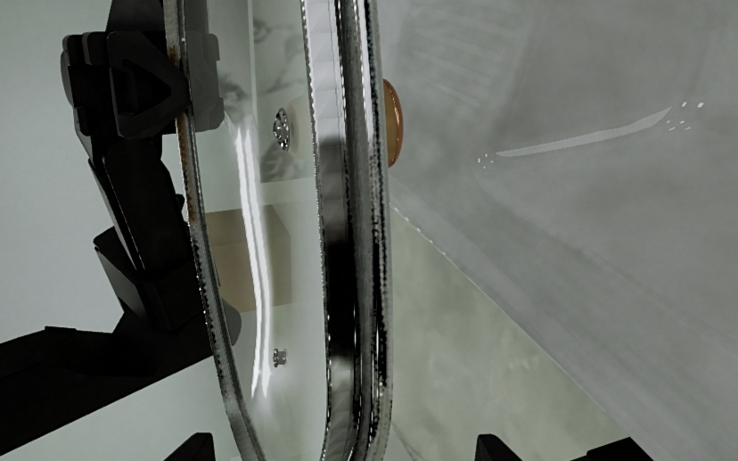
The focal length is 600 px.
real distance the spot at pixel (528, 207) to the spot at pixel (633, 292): 10.3 centimetres.
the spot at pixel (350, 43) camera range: 10.0 centimetres.
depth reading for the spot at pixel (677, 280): 30.6 centimetres.
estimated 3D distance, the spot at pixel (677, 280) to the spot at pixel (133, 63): 33.9 centimetres.
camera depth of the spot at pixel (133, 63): 37.4 centimetres.
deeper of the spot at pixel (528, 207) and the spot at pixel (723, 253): The spot at pixel (528, 207).
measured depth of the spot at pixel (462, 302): 204.3 centimetres.
